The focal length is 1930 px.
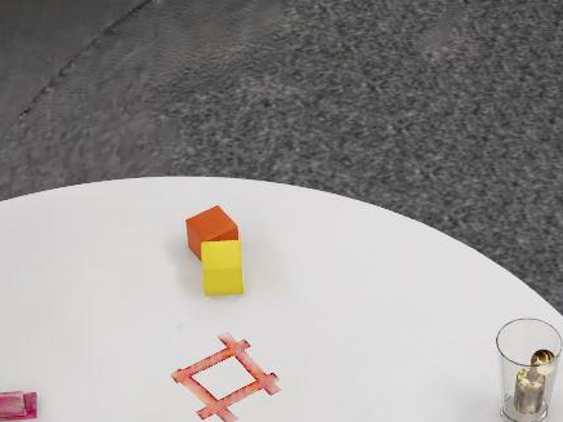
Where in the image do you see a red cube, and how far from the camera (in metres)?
(226,230), 2.451 metres

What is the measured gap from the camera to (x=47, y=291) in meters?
2.456

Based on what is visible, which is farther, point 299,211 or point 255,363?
point 299,211

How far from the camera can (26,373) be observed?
2351 mm

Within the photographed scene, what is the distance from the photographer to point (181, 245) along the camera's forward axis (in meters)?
2.507

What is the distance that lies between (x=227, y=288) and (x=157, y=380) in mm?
163

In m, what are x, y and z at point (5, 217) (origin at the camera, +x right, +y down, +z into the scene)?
(-0.364, 0.009, 2.563)

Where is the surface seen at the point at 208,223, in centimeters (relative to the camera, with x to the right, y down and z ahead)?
(-9.3, 1.6, 246.1)

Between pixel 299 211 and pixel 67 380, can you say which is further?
pixel 299 211

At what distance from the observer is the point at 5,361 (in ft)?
7.767

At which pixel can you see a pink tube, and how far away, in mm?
(14,407), 2279 mm

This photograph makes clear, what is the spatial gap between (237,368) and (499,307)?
0.336 meters

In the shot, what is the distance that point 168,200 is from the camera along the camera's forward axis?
257.3cm

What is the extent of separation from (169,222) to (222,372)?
0.281 meters

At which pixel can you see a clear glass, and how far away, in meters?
[535,359], 2.199 meters

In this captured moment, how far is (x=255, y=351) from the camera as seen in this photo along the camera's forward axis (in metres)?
2.361

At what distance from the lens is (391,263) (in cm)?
246.4

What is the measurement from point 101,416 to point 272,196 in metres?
0.430

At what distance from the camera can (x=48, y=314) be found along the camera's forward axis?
2.425 metres
